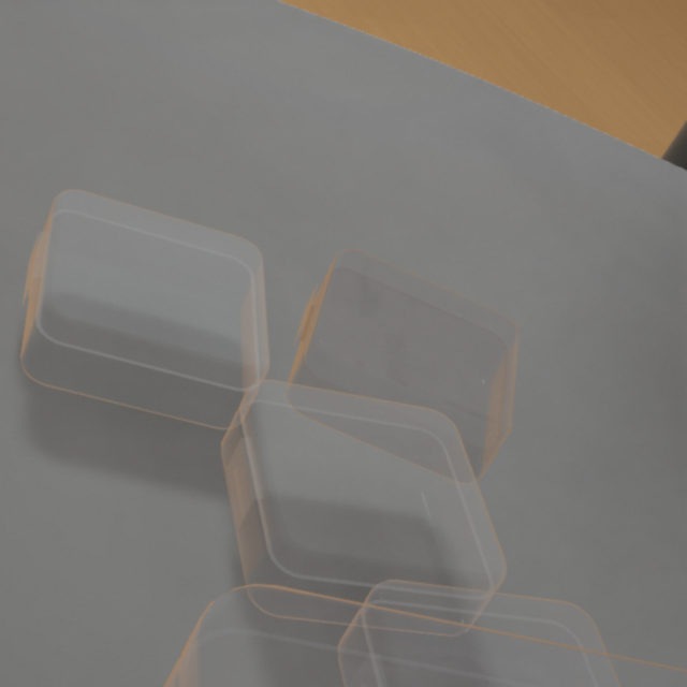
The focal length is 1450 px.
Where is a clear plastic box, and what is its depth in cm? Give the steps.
Pixel: (162, 336)
Opposite edges: (26, 278), (268, 339)
Size in pixels = √((268 - 26)² + (339 - 278)²) = 250 px
Real size ≈ 5.7 cm
Depth = focal length · real size / size in pixels = 1450 · 5.7 / 250 = 33.1 cm
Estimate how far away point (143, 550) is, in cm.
29.6
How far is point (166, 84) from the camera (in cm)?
45.0
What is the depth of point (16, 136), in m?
0.394
